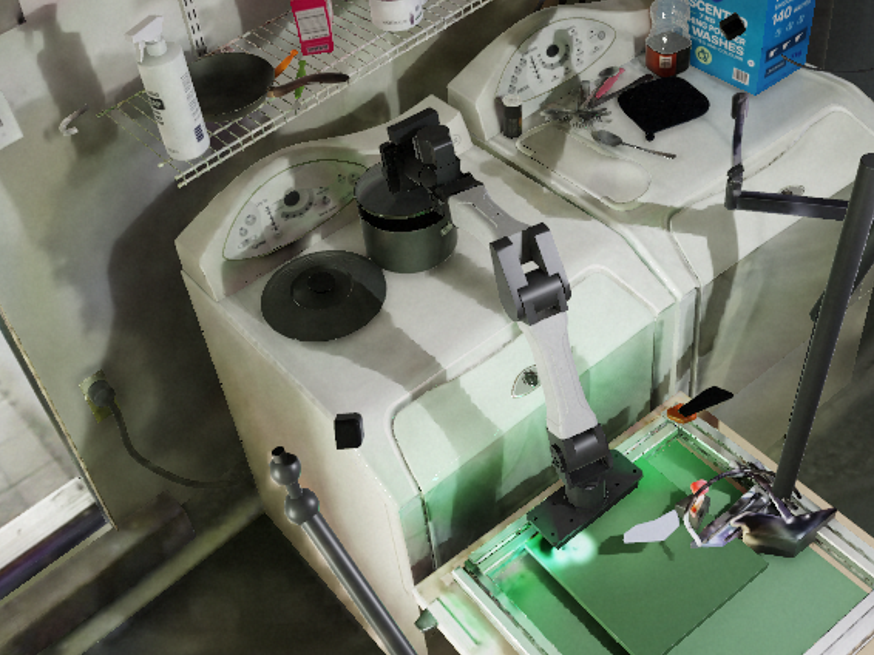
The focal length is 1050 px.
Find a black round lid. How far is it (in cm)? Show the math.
Location: (301, 302)
Edges: (261, 295), (385, 295)
Span in the image = 385 - 261 = 124 px
Physical span ≈ 24.4 cm
Distance = focal length × physical span / span in the image = 1050 × 24.4 / 124 = 206.6 cm
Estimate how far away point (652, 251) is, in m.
2.023
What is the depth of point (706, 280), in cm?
201.8
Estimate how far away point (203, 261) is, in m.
2.029
